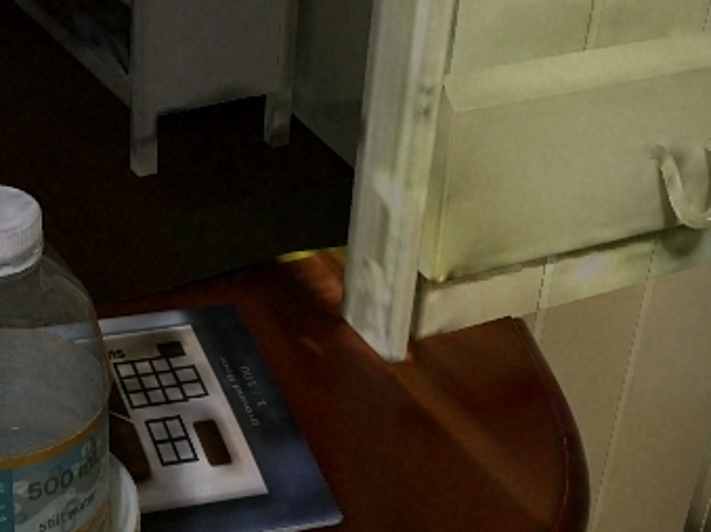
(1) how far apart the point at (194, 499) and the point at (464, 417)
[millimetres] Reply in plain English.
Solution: Straight-line distance, the point at (194, 499) to the point at (464, 417): 135 mm.
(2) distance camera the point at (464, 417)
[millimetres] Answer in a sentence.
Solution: Relative to the camera, the point at (464, 417) sits at a depth of 682 mm.
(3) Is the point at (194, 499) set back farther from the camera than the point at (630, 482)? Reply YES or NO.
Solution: NO
